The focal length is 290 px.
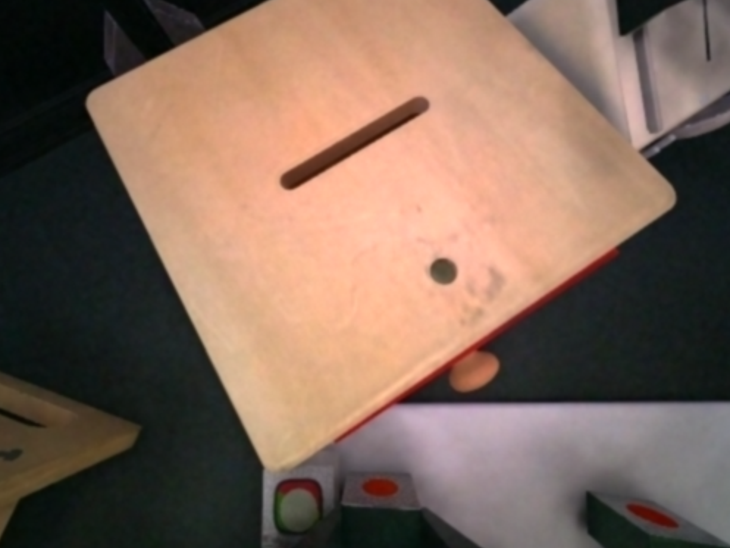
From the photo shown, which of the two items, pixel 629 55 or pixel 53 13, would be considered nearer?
pixel 629 55

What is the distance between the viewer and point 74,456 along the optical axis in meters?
0.140

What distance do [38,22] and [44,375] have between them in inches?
9.19

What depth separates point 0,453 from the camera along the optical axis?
0.125 meters

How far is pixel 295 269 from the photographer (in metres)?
0.090

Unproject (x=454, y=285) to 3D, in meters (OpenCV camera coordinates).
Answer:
(0.027, 0.003, 0.087)

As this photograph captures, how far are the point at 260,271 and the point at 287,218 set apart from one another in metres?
0.019

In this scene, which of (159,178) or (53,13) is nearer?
(159,178)

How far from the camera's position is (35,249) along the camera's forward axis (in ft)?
0.693

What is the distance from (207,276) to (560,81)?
138mm

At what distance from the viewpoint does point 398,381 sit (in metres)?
0.082

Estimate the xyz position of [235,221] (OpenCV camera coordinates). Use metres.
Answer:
(-0.042, -0.018, 0.094)

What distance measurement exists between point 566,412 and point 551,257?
0.136 m

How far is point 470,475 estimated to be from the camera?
0.167 metres

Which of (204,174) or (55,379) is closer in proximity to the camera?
(204,174)

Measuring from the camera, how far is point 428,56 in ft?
0.348

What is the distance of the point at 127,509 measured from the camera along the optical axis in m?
0.173
